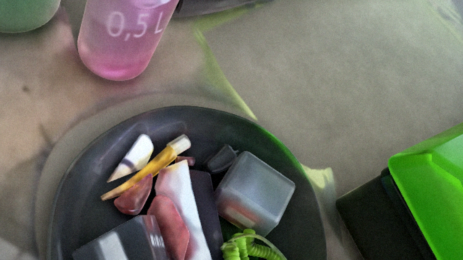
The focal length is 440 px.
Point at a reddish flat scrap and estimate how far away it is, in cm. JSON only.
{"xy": [167, 219], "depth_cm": 31.9}
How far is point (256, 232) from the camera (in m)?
0.366
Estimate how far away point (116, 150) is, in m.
0.347
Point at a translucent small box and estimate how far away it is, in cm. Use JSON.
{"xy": [238, 203], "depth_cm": 35.0}
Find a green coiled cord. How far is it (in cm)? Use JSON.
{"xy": [239, 243], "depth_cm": 35.0}
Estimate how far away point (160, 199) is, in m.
0.325
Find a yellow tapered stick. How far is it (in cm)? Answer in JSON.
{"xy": [167, 159], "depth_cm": 35.7}
